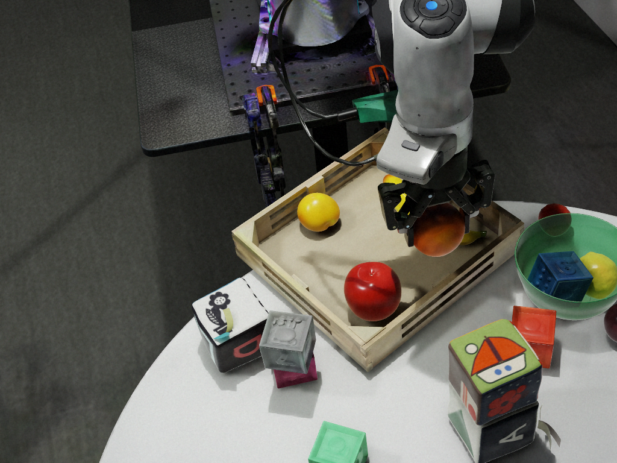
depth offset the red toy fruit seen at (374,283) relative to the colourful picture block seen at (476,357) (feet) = 0.6
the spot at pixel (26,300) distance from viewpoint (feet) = 7.7
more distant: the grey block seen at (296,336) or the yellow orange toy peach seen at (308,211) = yellow orange toy peach
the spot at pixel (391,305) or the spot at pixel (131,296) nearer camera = spot at pixel (391,305)
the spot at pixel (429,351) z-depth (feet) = 4.1
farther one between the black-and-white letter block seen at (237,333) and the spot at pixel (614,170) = spot at pixel (614,170)
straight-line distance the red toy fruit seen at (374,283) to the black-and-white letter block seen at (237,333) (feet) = 0.6
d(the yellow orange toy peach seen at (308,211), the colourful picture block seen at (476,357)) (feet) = 1.3
